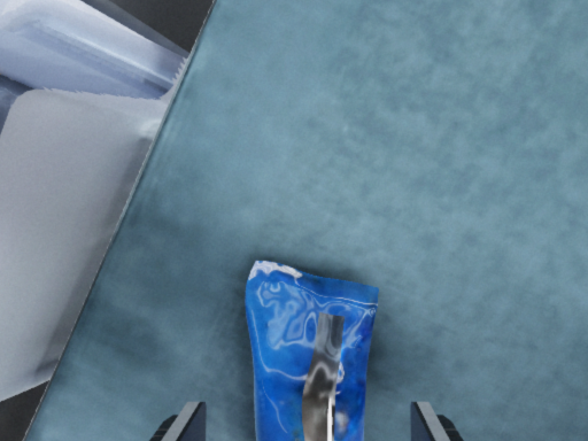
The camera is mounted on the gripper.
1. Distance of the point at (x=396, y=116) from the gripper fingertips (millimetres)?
Roughly 139 millimetres.
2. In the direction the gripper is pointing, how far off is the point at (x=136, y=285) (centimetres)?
Approximately 2.0 centimetres.
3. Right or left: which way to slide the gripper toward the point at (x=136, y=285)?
From what I can see, left.
